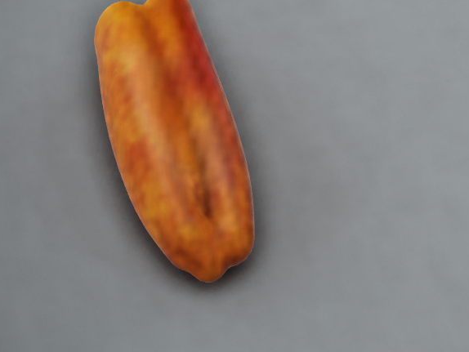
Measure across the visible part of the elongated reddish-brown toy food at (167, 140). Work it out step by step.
Physical span ≈ 2.3 cm
Edges: (115, 158), (233, 119)
Span in the image = √((233 - 115)² + (158 - 119)²) = 124 px
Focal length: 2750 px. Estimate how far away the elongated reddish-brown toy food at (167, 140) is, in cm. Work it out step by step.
Distance from the camera = focal length · physical span / span in the image = 2750 · 2.3 / 124 = 51.0 cm
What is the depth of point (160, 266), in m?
0.514
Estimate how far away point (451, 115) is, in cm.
55.0
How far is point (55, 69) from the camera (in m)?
0.550
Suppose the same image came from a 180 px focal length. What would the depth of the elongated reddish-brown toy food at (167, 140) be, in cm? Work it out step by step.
Distance from the camera = focal length · physical span / span in the image = 180 · 2.3 / 124 = 3.3 cm
